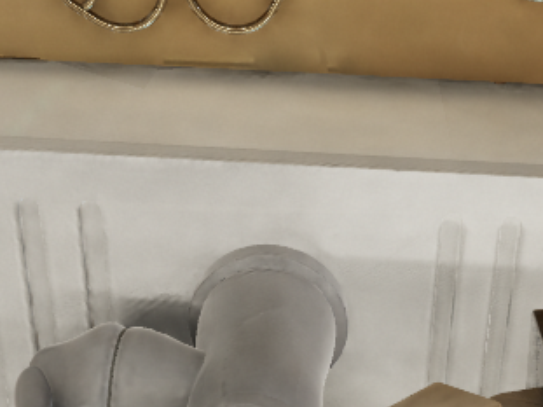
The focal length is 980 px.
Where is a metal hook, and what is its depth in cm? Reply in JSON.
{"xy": [82, 7], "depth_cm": 35.7}
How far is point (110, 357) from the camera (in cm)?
25.9
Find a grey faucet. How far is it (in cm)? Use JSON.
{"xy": [294, 329], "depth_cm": 27.7}
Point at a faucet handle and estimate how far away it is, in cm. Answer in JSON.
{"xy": [39, 386], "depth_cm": 25.7}
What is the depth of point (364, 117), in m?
0.352
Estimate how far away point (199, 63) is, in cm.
37.6
